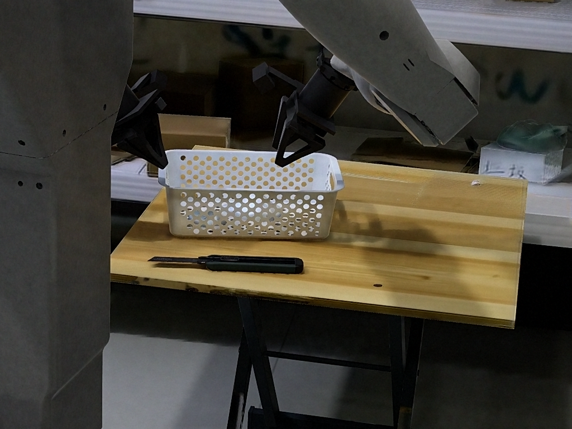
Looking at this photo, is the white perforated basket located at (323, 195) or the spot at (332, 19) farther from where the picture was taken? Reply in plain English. Between the white perforated basket located at (323, 195) and the spot at (332, 19), the more distant from the lens is the white perforated basket located at (323, 195).
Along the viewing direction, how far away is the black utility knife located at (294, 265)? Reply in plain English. In this image, the depth of the black utility knife located at (294, 265) is roughly 2.24 metres.
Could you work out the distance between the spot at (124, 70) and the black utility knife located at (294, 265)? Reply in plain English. A straight line from the spot at (124, 70) to the black utility knife located at (294, 265) would be 0.55 metres long.
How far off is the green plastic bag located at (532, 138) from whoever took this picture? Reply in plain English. Looking through the camera, the green plastic bag located at (532, 138) is about 2.90 metres away.
